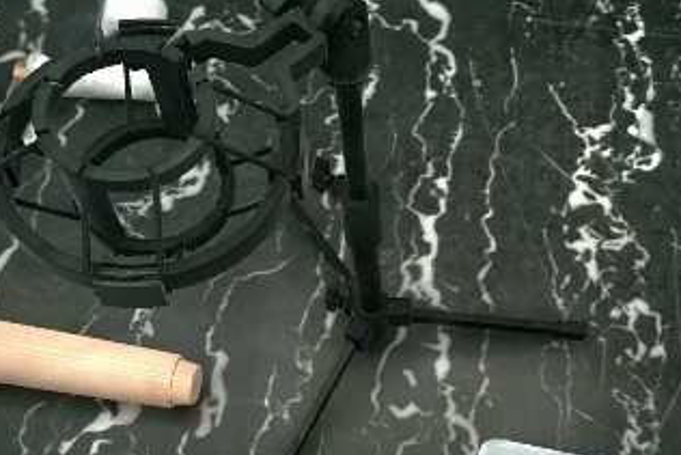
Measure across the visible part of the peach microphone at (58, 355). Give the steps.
Real span ≈ 3.2 cm
Edge pixels: (53, 389), (63, 332)
Apparent span = √((63 - 53)² + (389 - 332)²) = 58 px
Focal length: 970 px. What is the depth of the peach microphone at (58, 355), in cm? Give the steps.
Distance = focal length × real span / apparent span = 970 × 3.2 / 58 = 53.5 cm
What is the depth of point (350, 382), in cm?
56.1
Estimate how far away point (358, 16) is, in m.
0.327
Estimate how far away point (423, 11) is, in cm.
66.9
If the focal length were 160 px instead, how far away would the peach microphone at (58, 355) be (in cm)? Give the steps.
Distance = focal length × real span / apparent span = 160 × 3.2 / 58 = 8.8 cm
